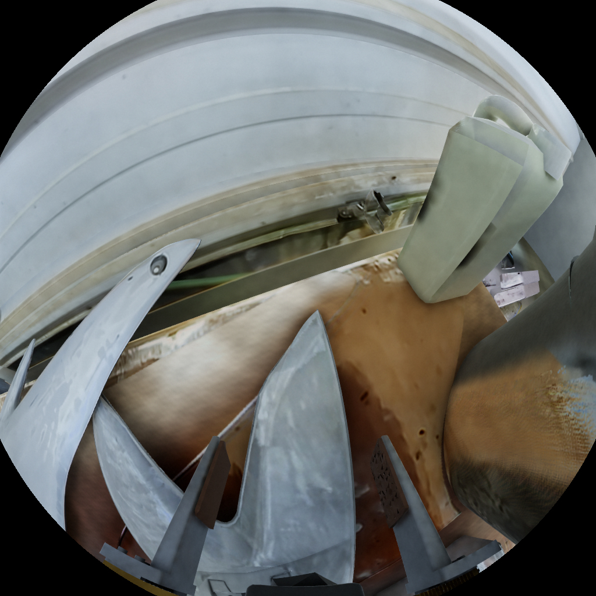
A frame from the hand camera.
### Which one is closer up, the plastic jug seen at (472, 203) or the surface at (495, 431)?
the surface at (495, 431)

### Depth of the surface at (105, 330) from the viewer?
15.6 centimeters

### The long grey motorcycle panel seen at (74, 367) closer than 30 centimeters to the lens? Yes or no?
yes

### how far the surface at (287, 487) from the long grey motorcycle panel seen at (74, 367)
22.7 centimeters

